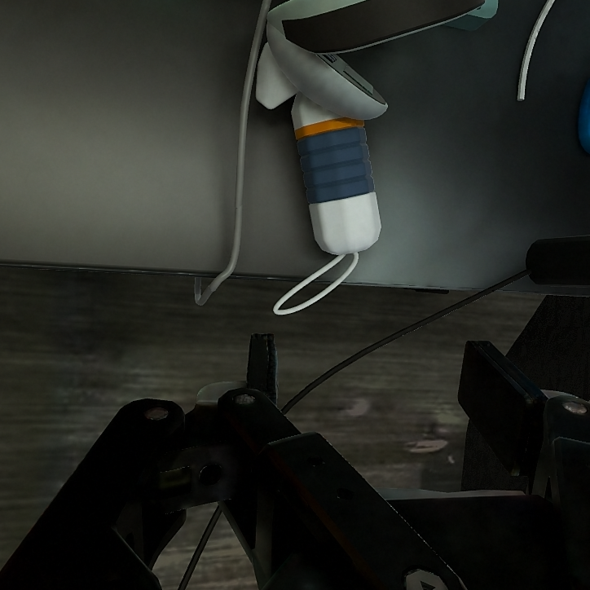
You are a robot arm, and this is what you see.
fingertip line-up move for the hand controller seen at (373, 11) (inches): right: 0.4 and up: 4.4
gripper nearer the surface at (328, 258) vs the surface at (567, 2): surface at (328, 258)
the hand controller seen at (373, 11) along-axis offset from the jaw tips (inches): 2.5
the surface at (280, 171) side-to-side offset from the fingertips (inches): left: 0.9
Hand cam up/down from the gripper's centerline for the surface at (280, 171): up
